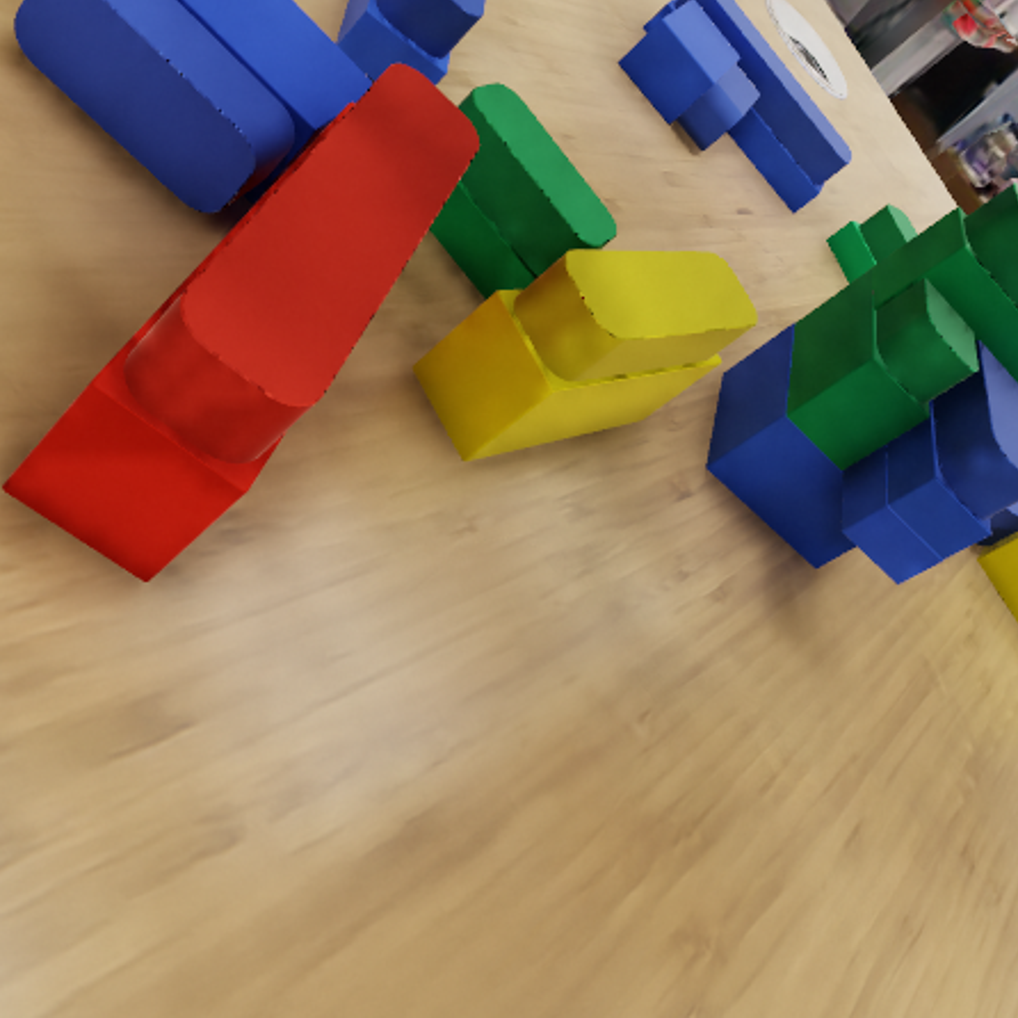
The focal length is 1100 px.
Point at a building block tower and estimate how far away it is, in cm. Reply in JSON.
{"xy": [779, 471], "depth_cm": 39.6}
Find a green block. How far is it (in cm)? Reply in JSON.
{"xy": [994, 277], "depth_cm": 37.4}
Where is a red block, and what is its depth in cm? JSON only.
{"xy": [252, 302], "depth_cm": 19.2}
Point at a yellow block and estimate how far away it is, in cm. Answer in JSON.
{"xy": [564, 322], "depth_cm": 28.1}
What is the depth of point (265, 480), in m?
0.25
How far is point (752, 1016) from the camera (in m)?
0.28
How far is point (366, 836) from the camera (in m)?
0.23
